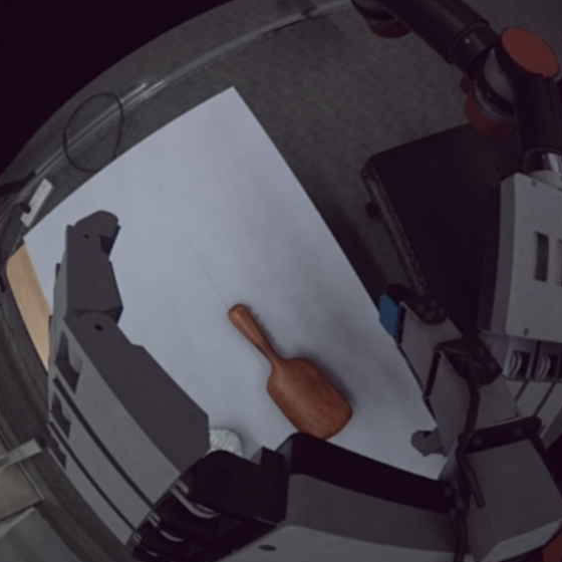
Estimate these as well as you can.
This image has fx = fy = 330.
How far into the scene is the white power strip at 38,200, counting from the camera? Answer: 1095 mm
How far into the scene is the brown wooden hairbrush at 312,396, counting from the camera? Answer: 451 mm
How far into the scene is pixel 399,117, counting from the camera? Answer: 1104 mm
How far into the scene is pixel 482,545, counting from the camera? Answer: 68 mm
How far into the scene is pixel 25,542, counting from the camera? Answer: 843 mm
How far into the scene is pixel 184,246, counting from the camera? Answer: 505 mm
